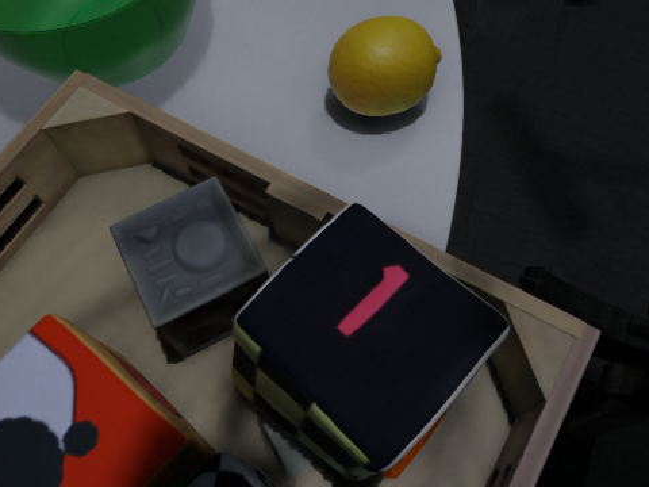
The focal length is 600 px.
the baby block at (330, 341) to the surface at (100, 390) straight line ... 84 mm.
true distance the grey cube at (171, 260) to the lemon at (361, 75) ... 140 mm.
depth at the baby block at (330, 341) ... 209 mm.
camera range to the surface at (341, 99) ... 337 mm.
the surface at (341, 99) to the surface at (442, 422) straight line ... 178 mm.
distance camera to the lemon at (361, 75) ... 318 mm.
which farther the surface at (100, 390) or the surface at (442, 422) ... The surface at (442, 422).
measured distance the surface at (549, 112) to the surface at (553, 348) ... 1104 mm.
